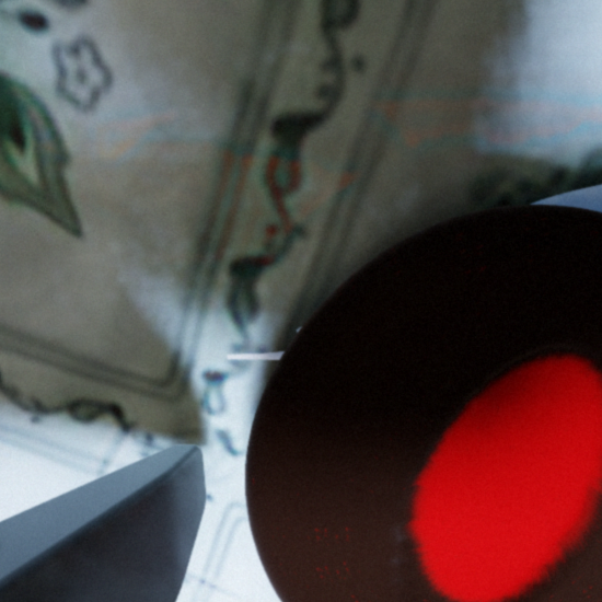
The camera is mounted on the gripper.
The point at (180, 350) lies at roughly 0.114 metres from the camera.
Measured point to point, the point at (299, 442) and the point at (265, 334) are 0.020 metres apart.
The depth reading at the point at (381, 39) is 0.088 metres.
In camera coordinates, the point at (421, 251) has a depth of 0.080 metres.
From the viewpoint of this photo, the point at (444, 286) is 0.079 metres away.
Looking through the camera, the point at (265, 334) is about 0.109 metres away.
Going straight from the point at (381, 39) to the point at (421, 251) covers 0.029 metres.
